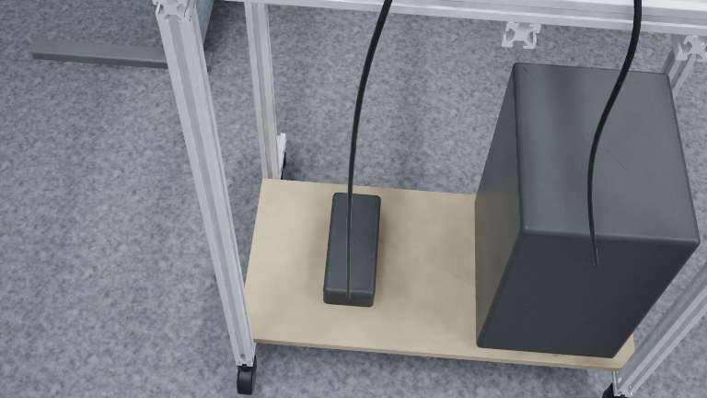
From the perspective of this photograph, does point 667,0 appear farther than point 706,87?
No

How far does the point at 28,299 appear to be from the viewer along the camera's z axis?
41.47 inches

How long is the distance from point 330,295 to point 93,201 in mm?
404

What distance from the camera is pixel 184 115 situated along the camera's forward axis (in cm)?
57.4

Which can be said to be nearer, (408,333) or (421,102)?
(408,333)

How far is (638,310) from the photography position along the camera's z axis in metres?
0.83

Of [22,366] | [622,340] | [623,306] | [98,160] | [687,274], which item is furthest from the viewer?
[98,160]

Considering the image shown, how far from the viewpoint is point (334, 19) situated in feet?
4.43

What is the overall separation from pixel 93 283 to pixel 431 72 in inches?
23.63

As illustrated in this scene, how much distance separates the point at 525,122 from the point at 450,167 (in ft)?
1.32

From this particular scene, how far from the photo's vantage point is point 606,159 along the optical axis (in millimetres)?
769

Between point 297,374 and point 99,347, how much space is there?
0.25 meters

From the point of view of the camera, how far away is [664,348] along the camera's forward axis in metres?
0.84

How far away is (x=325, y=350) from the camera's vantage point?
1028 millimetres

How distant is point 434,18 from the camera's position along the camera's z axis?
135.9 centimetres

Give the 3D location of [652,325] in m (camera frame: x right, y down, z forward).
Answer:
(0.387, 0.164, 1.061)

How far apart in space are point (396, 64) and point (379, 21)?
2.843ft

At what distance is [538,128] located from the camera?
2.582 ft

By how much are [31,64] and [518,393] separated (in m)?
0.88

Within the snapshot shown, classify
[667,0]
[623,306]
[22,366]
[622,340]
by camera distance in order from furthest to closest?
1. [22,366]
2. [622,340]
3. [623,306]
4. [667,0]

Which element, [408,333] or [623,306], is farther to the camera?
[408,333]

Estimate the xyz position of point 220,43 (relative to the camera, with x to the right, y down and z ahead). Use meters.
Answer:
(-0.213, -0.249, 1.312)

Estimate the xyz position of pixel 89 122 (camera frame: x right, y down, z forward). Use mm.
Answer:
(-392, -113, 1215)
